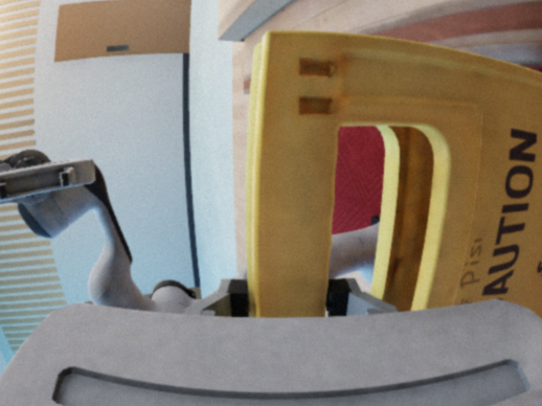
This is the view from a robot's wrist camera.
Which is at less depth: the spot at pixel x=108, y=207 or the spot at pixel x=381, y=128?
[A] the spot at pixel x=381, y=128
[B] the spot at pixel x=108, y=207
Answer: A
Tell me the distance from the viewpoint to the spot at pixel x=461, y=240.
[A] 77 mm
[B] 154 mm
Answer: B
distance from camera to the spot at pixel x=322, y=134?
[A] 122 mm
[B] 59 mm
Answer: A
